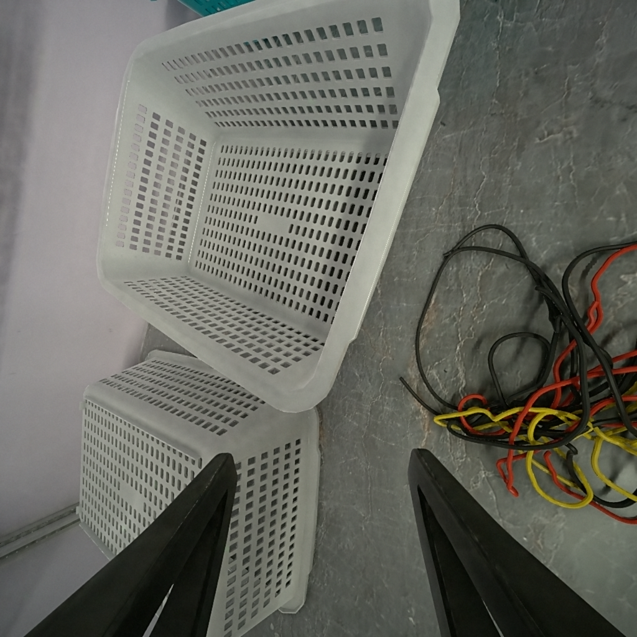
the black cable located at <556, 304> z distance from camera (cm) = 16.7
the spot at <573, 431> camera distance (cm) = 15.6
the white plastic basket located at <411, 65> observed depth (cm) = 17.2
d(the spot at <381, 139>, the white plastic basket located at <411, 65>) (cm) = 7.2
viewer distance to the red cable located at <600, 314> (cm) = 17.1
